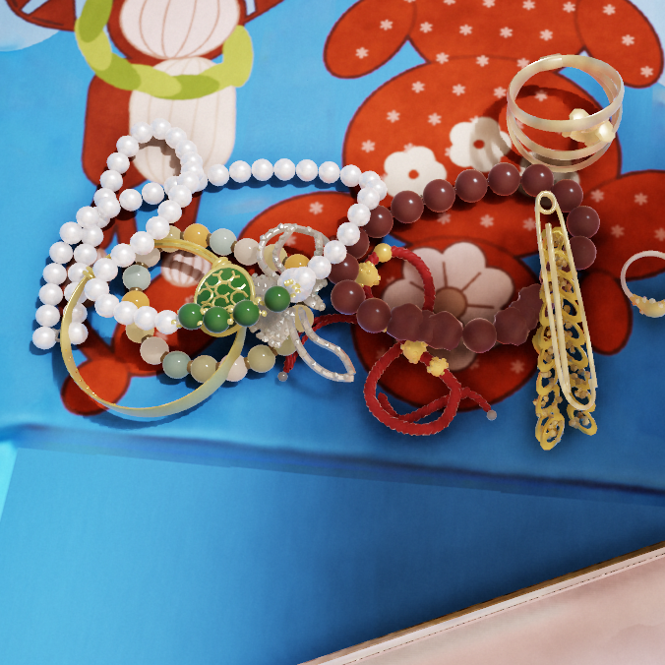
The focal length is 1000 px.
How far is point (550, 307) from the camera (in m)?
0.32
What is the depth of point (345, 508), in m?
0.32
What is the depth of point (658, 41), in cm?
36.8
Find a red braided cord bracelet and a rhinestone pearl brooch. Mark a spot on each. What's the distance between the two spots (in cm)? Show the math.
Red braided cord bracelet: at (402, 421), depth ≈ 31.6 cm
Rhinestone pearl brooch: at (275, 328), depth ≈ 32.1 cm
Difference across the image ≈ 5.1 cm
Depth difference = 32.1 − 31.6 = 0.5 cm
Distance = √(difference across the image² + depth difference²) = √(5.1² + 0.5²) = 5.1 cm
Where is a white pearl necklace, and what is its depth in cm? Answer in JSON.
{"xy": [212, 313], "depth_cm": 30.8}
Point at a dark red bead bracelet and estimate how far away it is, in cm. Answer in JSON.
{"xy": [437, 332], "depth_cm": 31.7}
